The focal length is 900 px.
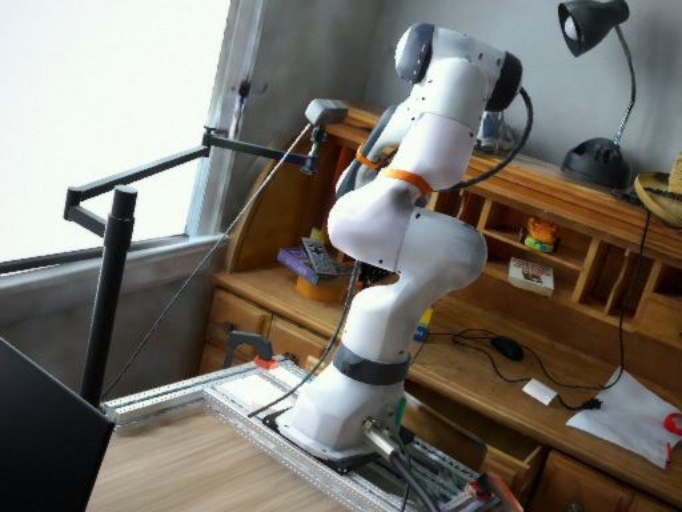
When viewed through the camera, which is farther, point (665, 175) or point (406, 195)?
point (665, 175)

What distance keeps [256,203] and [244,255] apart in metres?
0.134

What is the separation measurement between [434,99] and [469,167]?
760 millimetres

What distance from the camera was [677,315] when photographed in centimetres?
195.7

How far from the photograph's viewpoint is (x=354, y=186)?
180.4 cm

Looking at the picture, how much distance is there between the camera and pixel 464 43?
1484mm

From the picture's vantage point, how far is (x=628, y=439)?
1.817 m

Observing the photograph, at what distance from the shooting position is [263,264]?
2282 mm

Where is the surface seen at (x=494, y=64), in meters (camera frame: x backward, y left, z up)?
(-1.484, -0.254, 0.315)

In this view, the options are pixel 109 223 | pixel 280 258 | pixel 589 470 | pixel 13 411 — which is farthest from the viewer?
pixel 280 258

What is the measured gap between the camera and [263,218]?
2.202 m

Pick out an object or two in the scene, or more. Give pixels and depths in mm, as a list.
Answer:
- black desk lamp (594,164): 2085 mm
- black power cable (545,398): 1894 mm
- white paperback book (522,279): 2094 mm
- orange container (308,291): 2140 mm
- white paper sheet (617,414): 1910 mm

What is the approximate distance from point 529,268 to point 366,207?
0.914 meters

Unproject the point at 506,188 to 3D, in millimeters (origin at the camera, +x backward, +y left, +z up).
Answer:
(-2079, -383, 155)

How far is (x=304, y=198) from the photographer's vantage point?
2.337m

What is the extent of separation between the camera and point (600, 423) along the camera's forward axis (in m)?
1.849

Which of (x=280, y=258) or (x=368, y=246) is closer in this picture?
(x=368, y=246)

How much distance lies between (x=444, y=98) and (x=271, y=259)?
3.302 feet
